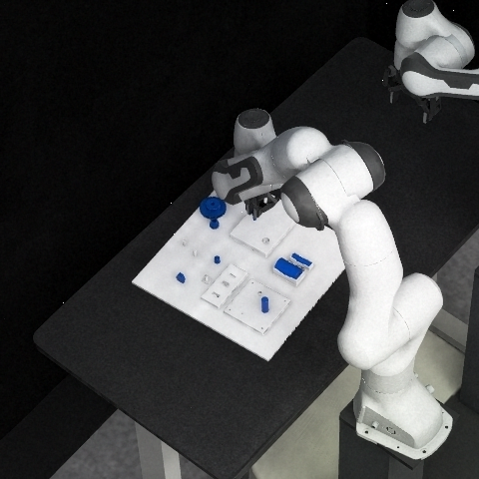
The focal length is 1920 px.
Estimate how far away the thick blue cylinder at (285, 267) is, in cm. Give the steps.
Actual size ~ 6.2 cm
Opposite edges: (276, 262), (300, 275)
Apparent size = sqrt((300 - 276)**2 + (275 - 262)**2) = 27 px
Distance = focal length * actual size / apparent size = 1920 * 6.2 / 27 = 440.9 cm
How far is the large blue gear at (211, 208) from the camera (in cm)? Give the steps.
Actual size ~ 6.4 cm
Opposite edges: (199, 208), (226, 208)
Apparent size = 226 - 199 = 27 px
Distance = focal length * actual size / apparent size = 1920 * 6.4 / 27 = 455.1 cm
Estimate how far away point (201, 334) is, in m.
4.330
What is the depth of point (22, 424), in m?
5.187
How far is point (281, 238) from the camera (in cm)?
448.0
